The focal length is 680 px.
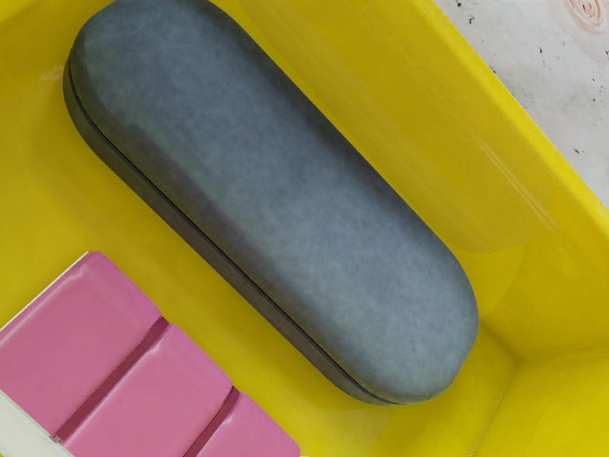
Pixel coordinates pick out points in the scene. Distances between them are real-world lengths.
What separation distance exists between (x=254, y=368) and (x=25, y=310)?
0.075 meters

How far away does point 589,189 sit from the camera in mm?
208

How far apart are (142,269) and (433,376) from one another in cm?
9.7

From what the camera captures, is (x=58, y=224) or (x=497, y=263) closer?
(x=58, y=224)

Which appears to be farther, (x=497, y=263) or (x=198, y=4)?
(x=497, y=263)

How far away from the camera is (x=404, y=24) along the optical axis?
0.196 meters

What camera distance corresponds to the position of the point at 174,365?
18.7 centimetres

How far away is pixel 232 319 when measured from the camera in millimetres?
220

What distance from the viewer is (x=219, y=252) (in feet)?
0.674

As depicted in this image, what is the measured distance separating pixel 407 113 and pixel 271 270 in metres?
0.068

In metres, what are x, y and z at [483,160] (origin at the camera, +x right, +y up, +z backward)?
(0.056, 0.022, -0.213)

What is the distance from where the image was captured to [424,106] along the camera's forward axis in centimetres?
21.2

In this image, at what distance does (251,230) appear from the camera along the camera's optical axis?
197 millimetres

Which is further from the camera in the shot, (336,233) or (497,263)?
(497,263)

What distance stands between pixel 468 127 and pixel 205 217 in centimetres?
8.5

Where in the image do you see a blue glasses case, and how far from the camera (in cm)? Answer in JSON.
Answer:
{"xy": [250, 216], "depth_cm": 19.7}

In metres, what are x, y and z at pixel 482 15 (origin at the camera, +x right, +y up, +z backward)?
(0.087, 0.104, -0.330)

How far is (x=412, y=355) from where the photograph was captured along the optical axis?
0.210 m
